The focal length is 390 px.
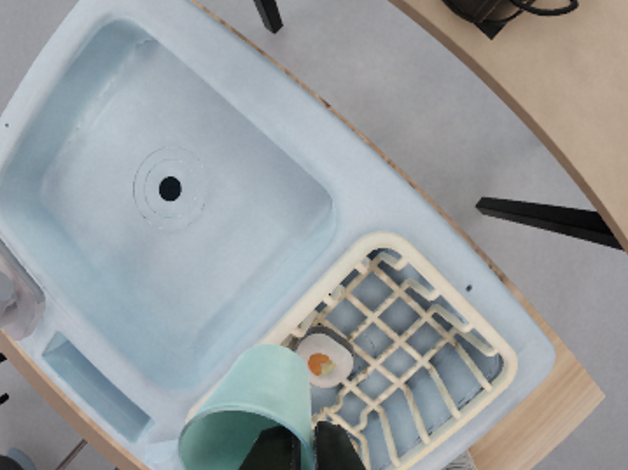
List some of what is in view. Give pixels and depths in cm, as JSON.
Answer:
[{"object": "yellow dish rack", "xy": [282, 334], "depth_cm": 21.0}]

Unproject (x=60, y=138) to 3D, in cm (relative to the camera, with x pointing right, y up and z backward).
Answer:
(-19.4, 7.5, -25.3)

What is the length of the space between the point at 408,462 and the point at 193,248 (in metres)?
0.21

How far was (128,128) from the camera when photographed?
26.1cm

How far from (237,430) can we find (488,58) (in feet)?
1.10

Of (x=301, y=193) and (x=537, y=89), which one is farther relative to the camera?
(x=537, y=89)

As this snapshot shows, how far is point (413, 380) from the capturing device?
27.6cm

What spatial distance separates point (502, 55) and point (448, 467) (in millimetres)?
355

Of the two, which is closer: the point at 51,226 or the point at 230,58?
the point at 230,58

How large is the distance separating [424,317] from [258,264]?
0.12 m

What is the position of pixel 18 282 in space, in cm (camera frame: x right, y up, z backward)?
(-19.8, -3.1, -21.1)

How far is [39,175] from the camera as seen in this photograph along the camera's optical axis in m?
0.26

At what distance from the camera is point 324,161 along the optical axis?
0.674 ft

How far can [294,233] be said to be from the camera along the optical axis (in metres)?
0.27

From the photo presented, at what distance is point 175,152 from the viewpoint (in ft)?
0.86

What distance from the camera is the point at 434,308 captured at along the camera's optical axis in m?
0.26

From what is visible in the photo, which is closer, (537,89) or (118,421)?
(118,421)

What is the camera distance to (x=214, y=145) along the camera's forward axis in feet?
0.85
